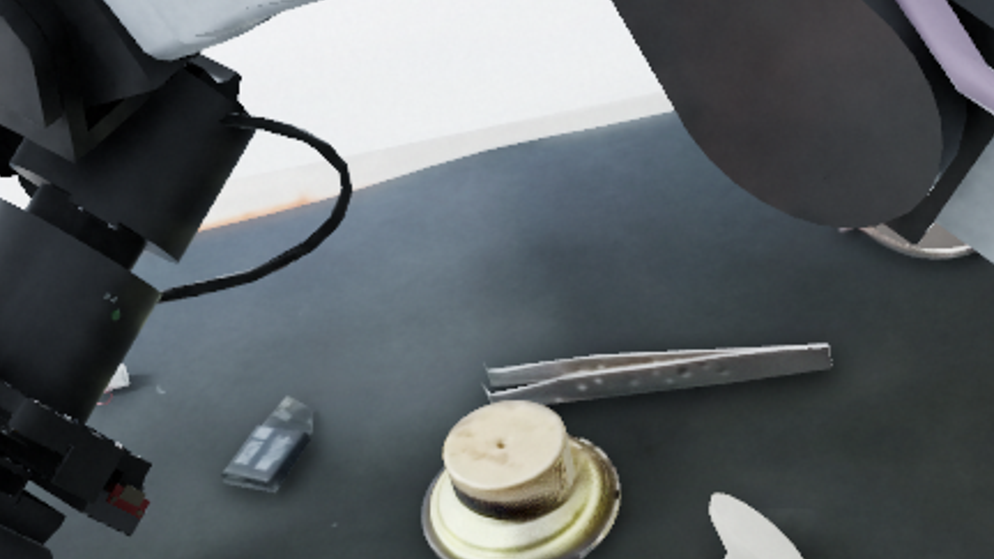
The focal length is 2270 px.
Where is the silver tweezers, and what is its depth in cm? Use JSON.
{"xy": [670, 373], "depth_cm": 76.1}
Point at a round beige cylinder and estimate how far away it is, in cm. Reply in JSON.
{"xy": [523, 509], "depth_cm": 71.2}
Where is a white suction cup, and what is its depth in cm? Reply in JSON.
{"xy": [737, 521], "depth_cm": 68.7}
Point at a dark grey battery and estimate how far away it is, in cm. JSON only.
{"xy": [272, 458], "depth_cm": 76.8}
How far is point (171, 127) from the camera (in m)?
0.652
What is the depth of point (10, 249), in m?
0.647
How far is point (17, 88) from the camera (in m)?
0.600
